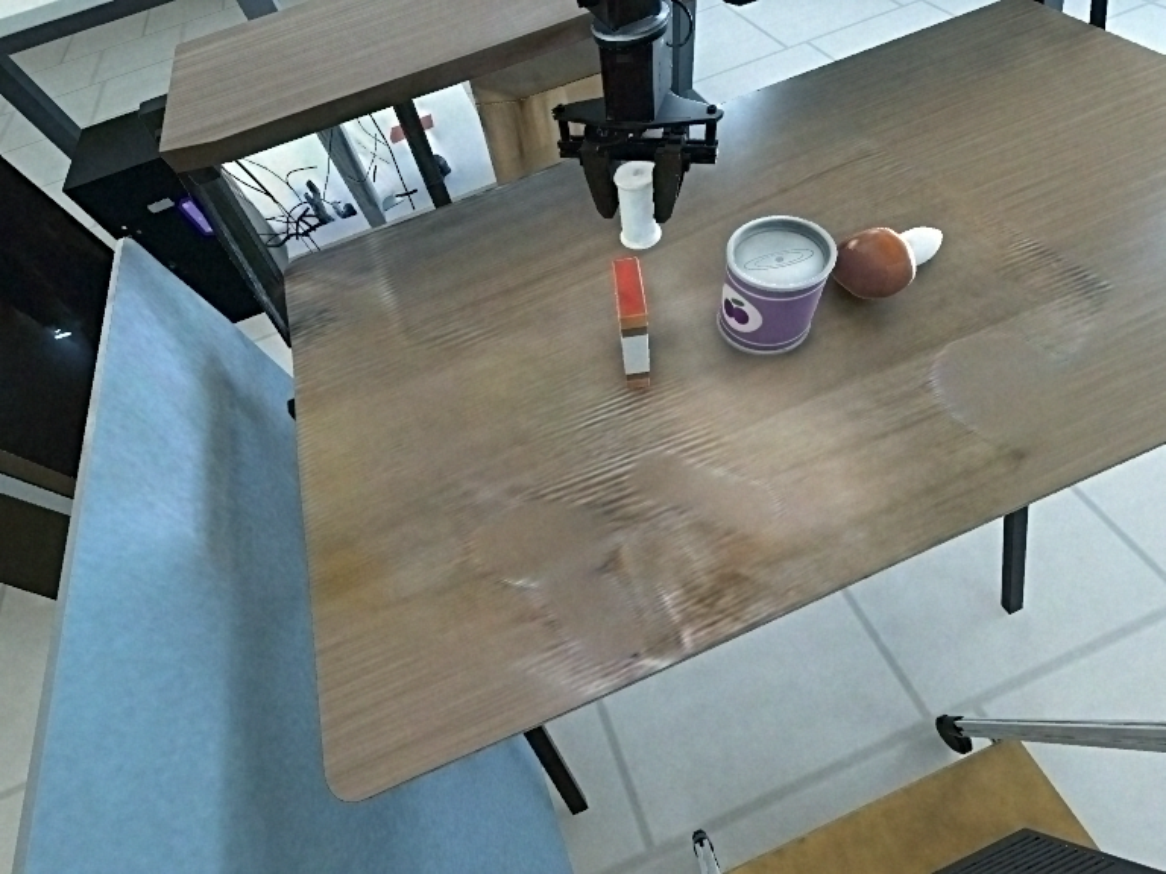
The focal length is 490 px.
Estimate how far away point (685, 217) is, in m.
0.415
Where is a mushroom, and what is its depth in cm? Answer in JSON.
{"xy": [863, 263], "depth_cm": 31.9}
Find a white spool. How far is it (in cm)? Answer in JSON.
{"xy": [636, 223], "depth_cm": 33.6}
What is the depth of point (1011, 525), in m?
0.781
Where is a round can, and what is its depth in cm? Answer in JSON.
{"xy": [776, 266], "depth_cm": 30.0}
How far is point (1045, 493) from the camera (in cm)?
26.6
